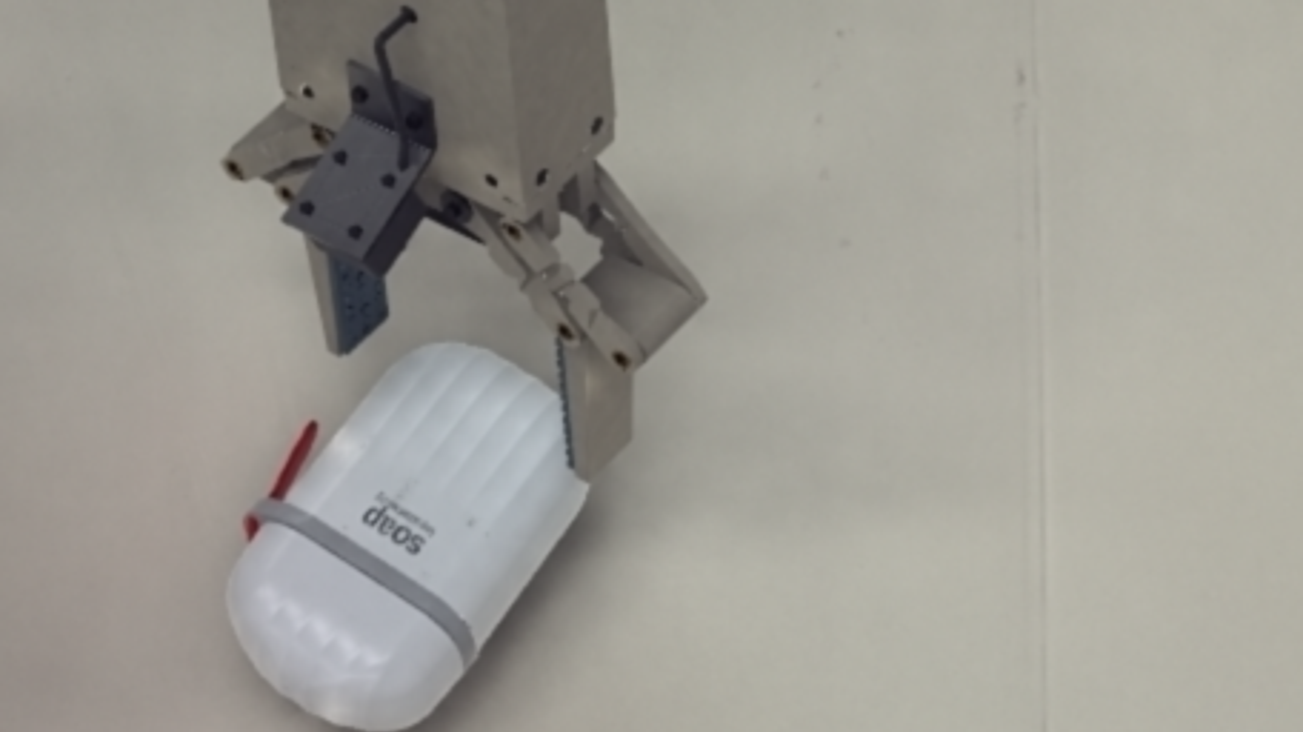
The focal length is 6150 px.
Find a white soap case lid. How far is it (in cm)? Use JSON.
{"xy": [315, 596], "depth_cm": 165.6}
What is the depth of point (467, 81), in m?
1.558
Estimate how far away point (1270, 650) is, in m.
1.718
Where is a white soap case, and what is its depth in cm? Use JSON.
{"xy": [444, 427], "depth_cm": 168.1}
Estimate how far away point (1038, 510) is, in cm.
173.0
